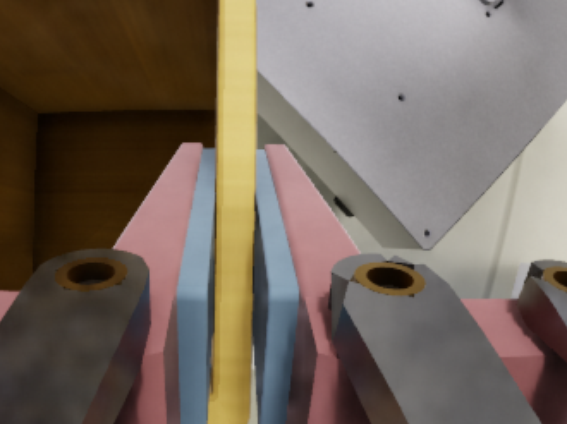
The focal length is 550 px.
> Using depth, how far is the point at (493, 212) from the point at (476, 230)? Use centimetres. Use a full sentence.
The distance from the point at (493, 212) to the point at (476, 230) is 6.2 centimetres.
> Need depth of the point at (493, 212) from the camera. Use centimetres. Use a full sentence.
The point at (493, 212) has a depth from the camera of 120.0 centimetres.
> Now find how far the point at (119, 66) is from the point at (241, 150). Use centimetres. Use a full sentence.
Going straight from the point at (241, 150) to the point at (119, 66) covers 8.9 centimetres.
> closer one? the point at (476, 230) / the point at (205, 141)
Use a full sentence.
The point at (476, 230) and the point at (205, 141) differ in depth, and the closer of them is the point at (205, 141).
> How far off is the point at (182, 253) from whoever took this picture? Use centimetres. Use a full sentence.
As far as I can tell, the point at (182, 253) is 6.1 centimetres from the camera.
> From the camera, how far is the point at (241, 150)? Use centimetres. Use a full sentence.
The depth at the point at (241, 150) is 8.2 centimetres.
